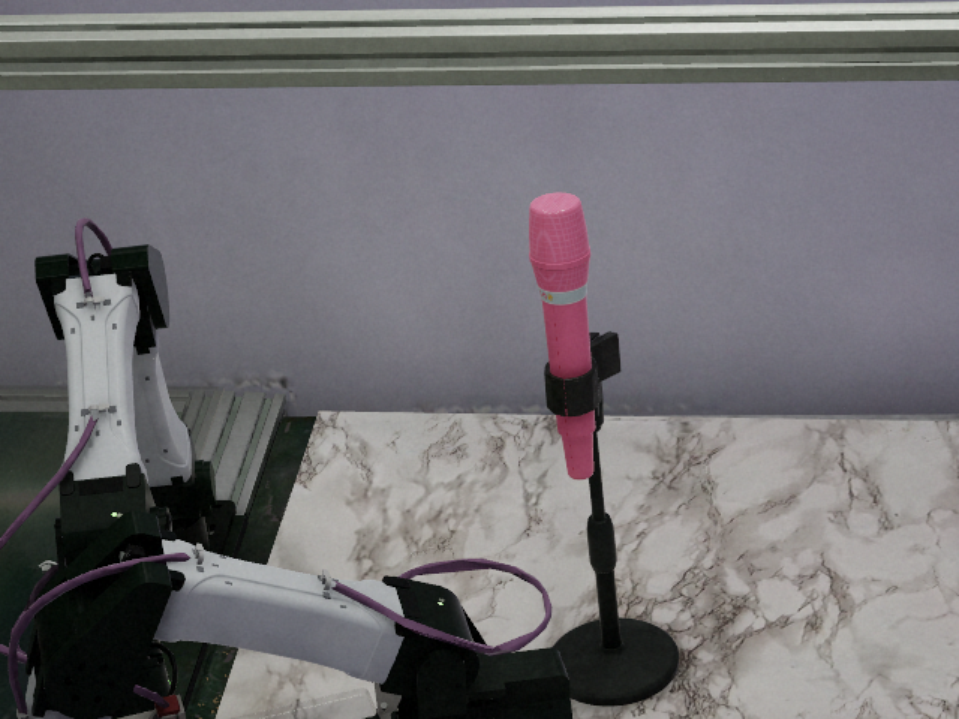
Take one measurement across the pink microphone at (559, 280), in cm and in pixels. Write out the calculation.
True size ≈ 14.9 cm
Edges: (558, 193), (561, 377)
Apparent size = sqrt((561 - 558)^2 + (377 - 193)^2) = 184 px
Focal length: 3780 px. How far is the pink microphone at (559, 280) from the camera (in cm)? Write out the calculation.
Distance from the camera = focal length * true size / apparent size = 3780 * 14.9 / 184 = 306.1 cm
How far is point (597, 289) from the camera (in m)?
3.467
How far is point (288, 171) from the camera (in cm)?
345.2
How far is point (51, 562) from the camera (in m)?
3.363
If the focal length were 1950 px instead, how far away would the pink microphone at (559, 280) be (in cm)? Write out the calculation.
Distance from the camera = focal length * true size / apparent size = 1950 * 14.9 / 184 = 157.9 cm
